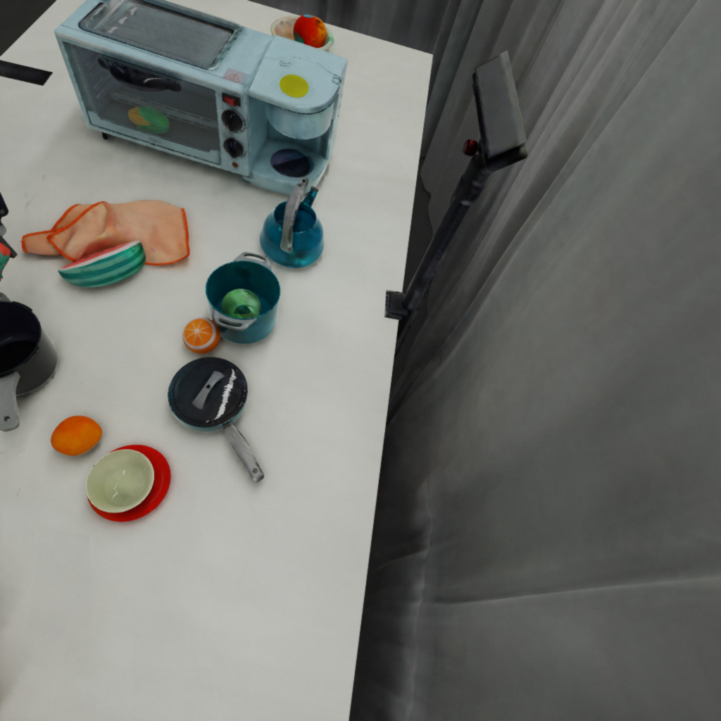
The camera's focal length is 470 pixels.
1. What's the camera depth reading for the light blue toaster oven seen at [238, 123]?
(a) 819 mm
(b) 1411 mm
a
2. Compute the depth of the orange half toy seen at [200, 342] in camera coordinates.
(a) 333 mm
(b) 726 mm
b
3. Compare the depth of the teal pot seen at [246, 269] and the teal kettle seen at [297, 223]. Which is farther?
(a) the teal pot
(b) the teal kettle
b
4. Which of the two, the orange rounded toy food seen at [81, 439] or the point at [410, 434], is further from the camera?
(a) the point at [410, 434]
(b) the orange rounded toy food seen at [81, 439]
a
